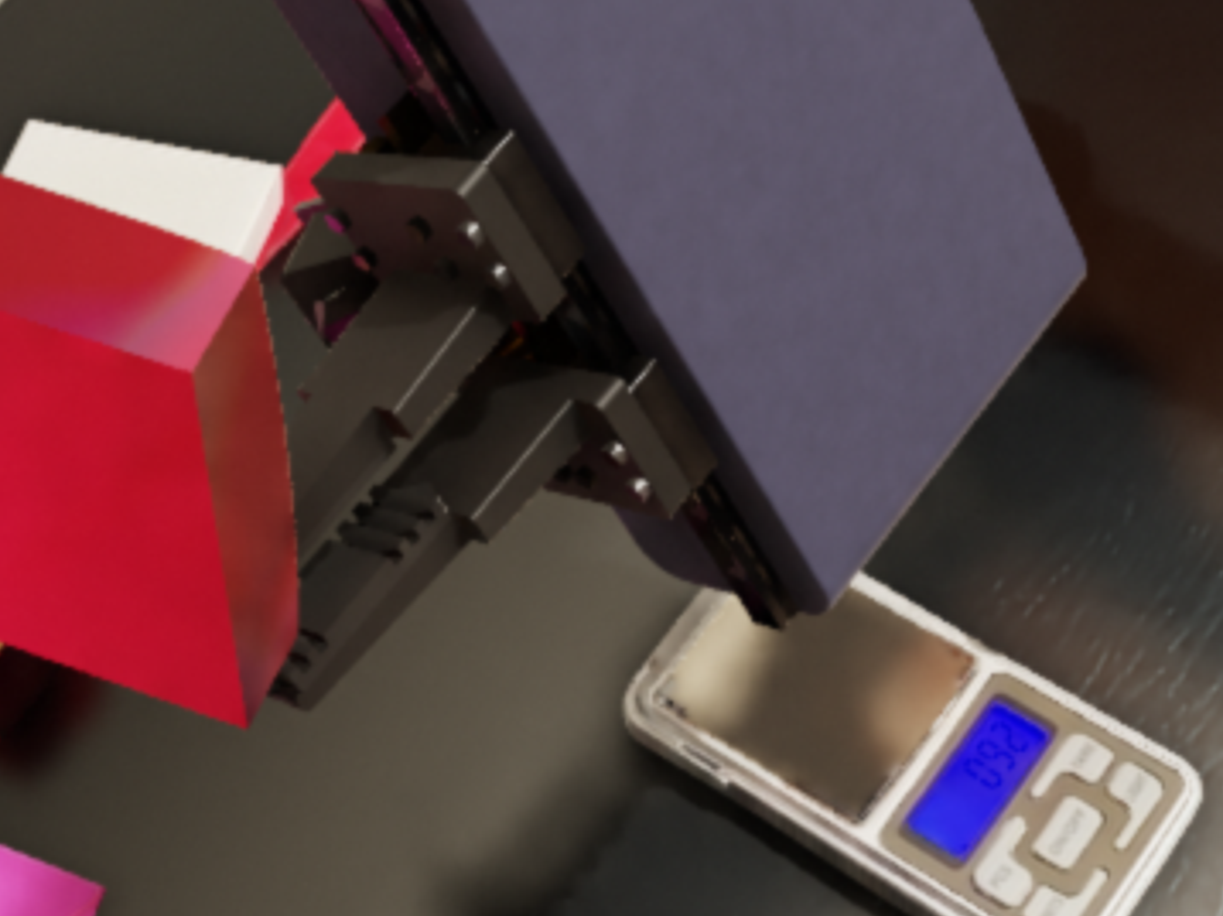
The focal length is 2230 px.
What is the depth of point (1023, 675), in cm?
50.2
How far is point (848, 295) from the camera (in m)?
0.362
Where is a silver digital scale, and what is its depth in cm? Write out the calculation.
Location: (1036, 866)
Edge pixels: (687, 608), (1140, 897)
Size in the image = √((1140 - 687)² + (897 - 608)²) = 537 px
Physical size ≈ 11.8 cm
Distance from the camera = focal length × physical size / size in the image = 2230 × 11.8 / 537 = 49.0 cm
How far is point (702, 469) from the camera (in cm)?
35.5
